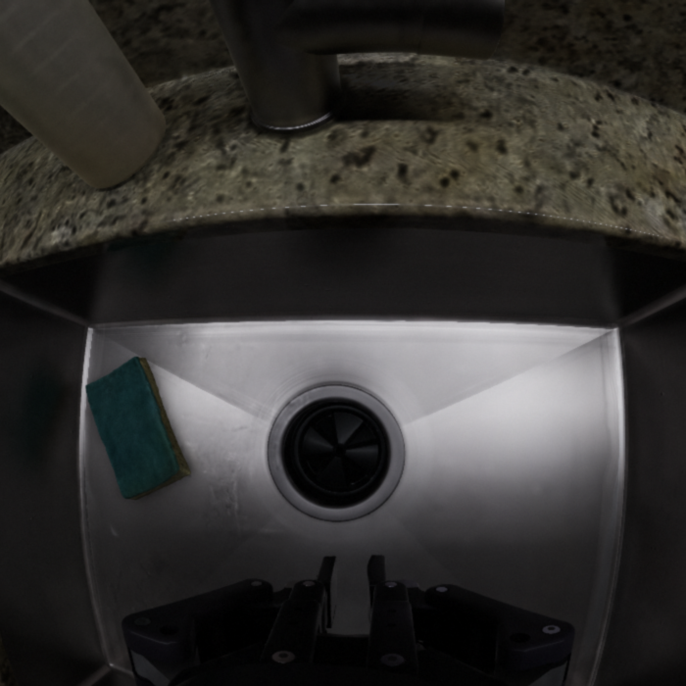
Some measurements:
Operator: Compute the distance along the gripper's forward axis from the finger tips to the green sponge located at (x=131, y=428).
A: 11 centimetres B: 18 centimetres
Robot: A
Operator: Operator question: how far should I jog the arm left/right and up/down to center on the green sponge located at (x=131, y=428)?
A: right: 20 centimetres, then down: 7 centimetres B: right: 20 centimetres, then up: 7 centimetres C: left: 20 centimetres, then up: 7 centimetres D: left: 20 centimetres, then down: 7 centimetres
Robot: C
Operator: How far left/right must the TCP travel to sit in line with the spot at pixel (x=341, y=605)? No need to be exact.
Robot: Left: 2 centimetres
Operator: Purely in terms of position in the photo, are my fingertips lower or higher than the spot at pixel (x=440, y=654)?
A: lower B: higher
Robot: B
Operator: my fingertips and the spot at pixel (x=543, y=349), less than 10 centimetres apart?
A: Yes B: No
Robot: B
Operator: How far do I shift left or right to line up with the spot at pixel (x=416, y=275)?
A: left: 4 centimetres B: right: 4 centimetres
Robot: B
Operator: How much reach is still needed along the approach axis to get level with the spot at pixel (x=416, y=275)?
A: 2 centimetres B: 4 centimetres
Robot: B
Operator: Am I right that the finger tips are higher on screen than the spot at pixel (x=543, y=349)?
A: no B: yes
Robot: A
